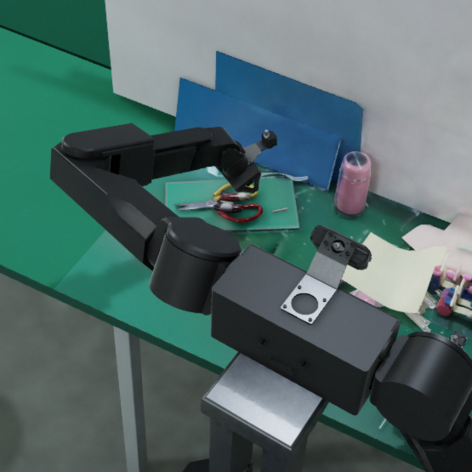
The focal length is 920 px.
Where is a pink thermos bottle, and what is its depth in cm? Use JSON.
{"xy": [346, 200], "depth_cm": 211.5}
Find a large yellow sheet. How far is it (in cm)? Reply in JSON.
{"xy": [409, 281], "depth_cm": 199.2}
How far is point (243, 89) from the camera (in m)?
2.157
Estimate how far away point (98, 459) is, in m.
2.472
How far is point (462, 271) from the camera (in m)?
2.030
